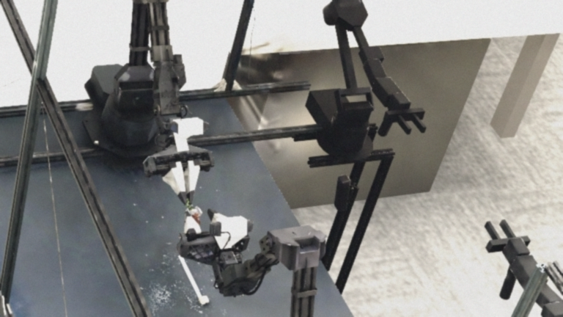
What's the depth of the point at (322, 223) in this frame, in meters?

4.45 m.

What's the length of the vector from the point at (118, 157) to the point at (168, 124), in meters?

0.33 m.

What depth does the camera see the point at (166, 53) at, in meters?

3.10 m.

